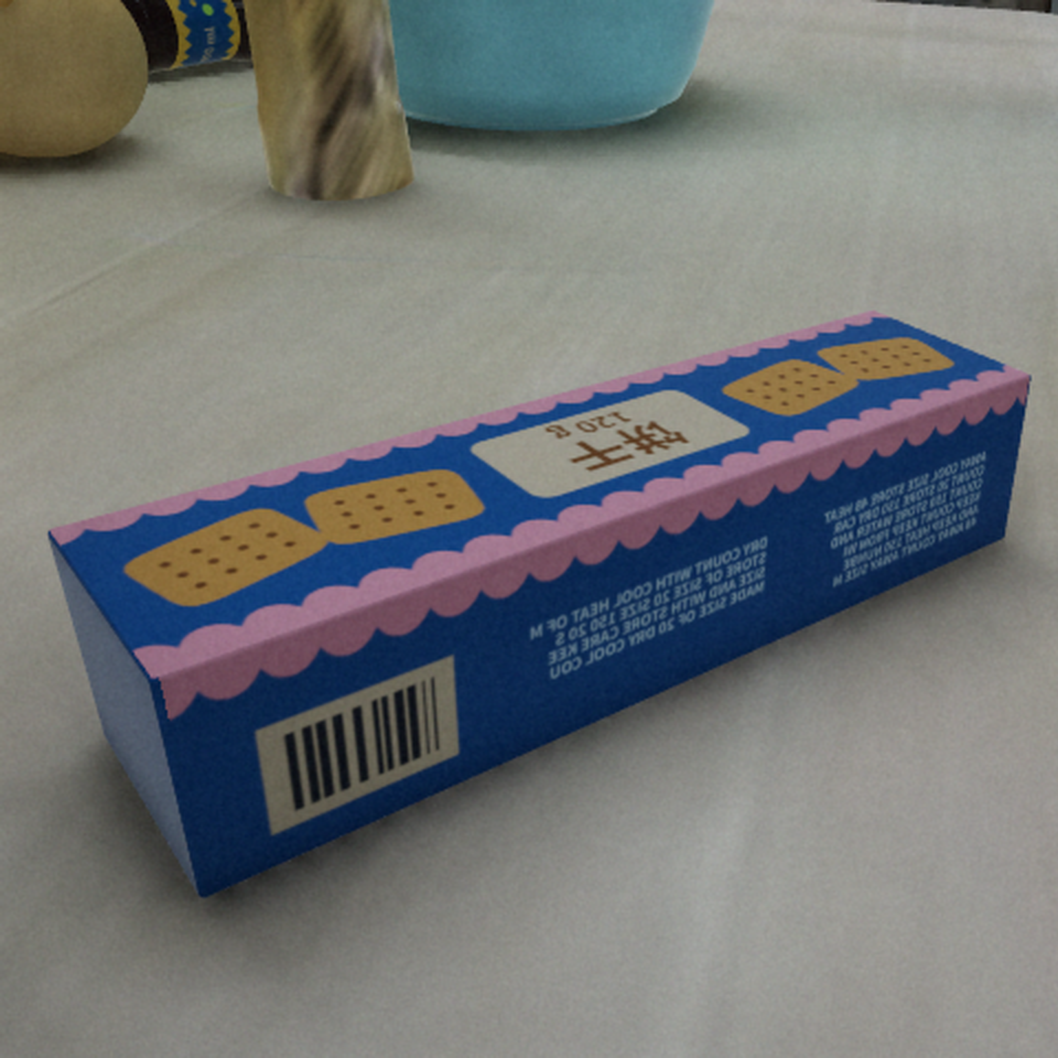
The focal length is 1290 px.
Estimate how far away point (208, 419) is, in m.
0.378
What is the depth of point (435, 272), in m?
0.503
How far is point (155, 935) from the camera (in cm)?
20.8
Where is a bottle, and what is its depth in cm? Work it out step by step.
Pixel: (344, 144)
Opposite edges: (255, 106), (398, 85)
Size in the image = sqrt((398 - 255)^2 + (106 - 85)^2) = 145 px
True size ≈ 6.4 cm
Distance from the camera = focal length * true size / size in the image = 1290 * 6.4 / 145 = 56.9 cm
